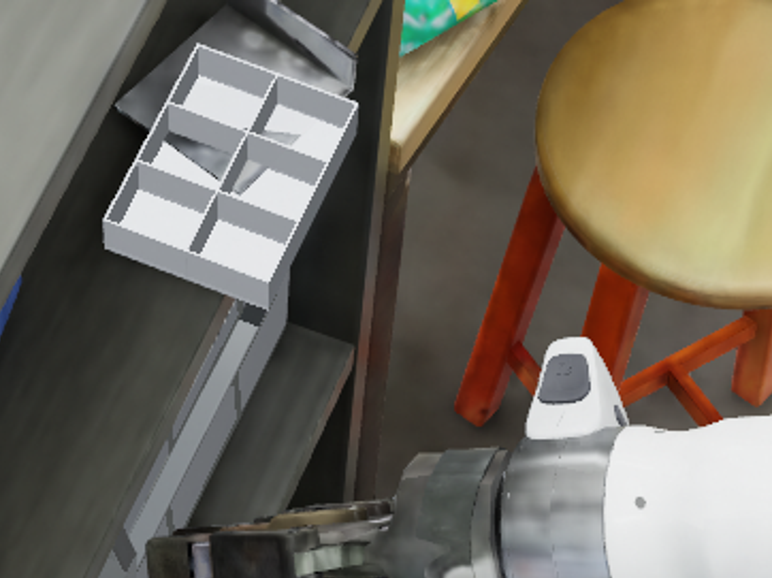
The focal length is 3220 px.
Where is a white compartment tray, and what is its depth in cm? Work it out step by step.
Pixel: (197, 239)
Opposite edges: (149, 134), (314, 217)
Apparent span = sqrt((314 - 149)**2 + (217 - 134)**2) = 185 px
Real span ~ 9.4 cm
Depth = focal length * real span / apparent span = 3220 * 9.4 / 185 = 163.6 cm
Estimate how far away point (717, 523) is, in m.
1.32
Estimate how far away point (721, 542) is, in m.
1.32
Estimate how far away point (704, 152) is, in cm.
271.9
